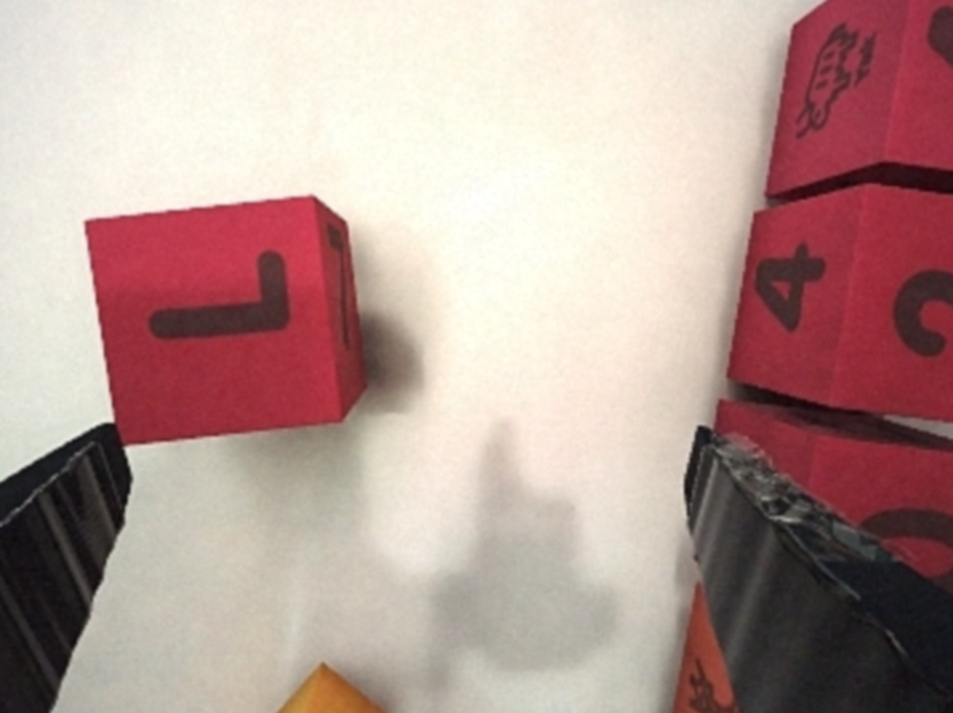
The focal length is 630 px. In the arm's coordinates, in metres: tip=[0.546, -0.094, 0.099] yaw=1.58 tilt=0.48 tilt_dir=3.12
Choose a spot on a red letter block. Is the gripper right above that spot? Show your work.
Red letter block: pixel (203, 344)
Where the gripper would land: (422, 374)
Error right in the picture ≈ -0.046 m
Error up in the picture ≈ 0.012 m
Picture right, in the arm's axes = (cos(yaw), sin(yaw)) = (cos(1.58), sin(1.58)) = (-0.009, 1.000)
Picture up, in the arm's axes = (-sin(yaw), cos(yaw)) = (-1.000, -0.009)
Move = error right × picture right + error up × picture up = -0.046 × (-0.009, 1.000) + 0.012 × (-1.000, -0.009) = (-0.012, -0.046) m
Goal = tip + move = (0.546, -0.094) + (-0.012, -0.046) = (0.534, -0.140) m
Distance to move = √((-0.012)² + (-0.046)²) = 0.048 m
Lined up (within 0.02 m)? 0.048 ≥ 0.02, so no
